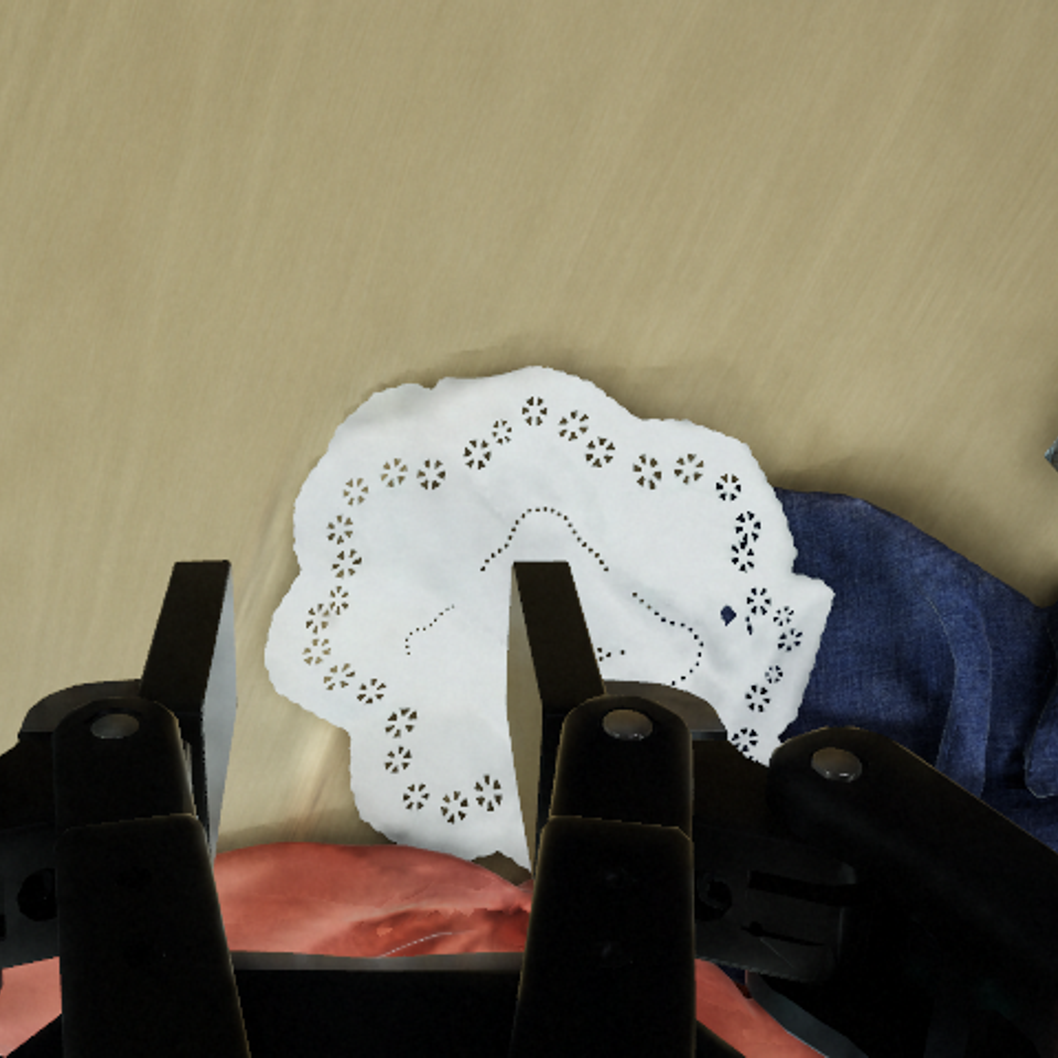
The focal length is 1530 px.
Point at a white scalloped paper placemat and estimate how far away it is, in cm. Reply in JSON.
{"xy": [461, 684], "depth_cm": 64.6}
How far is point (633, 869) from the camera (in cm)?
11.6
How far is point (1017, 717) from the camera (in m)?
0.636
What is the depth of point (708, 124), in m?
0.548
